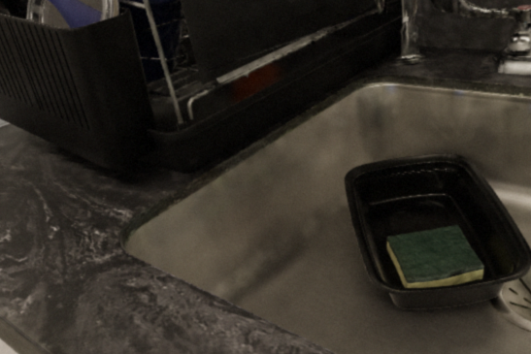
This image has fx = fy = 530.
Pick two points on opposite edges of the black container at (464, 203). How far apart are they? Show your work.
True size ≈ 15.7 cm
Edges: (358, 245), (510, 215)
Apparent size = √((510 - 358)² + (245 - 215)²) = 155 px
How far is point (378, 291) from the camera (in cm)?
53.5
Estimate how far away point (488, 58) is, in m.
0.648
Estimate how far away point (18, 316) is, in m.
0.345
